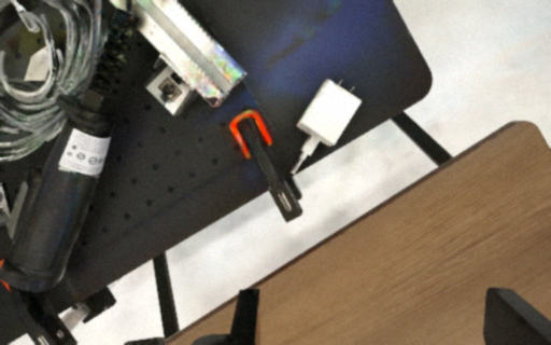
How far is pixel (173, 314) away from the black cylinder @ (44, 189)? Roughly 639mm
Depth check: is the black cylinder @ (44, 189) in front of pixel (173, 314) from the camera's point of view? Yes or no? Yes
is the camera less than 900mm away from the white charger @ (341, 104)
Yes or no? Yes
Taking 300mm as the threshold, is pixel (464, 344) beyond it from the camera? Yes or no? Yes
Straight-line distance, pixel (417, 39) to the white charger @ (341, 104)? Roughly 816mm
Which sits in front relative to the camera, pixel (142, 149) or pixel (270, 201)? Pixel (142, 149)
how far pixel (213, 207) from pixel (464, 344) Roughly 301mm
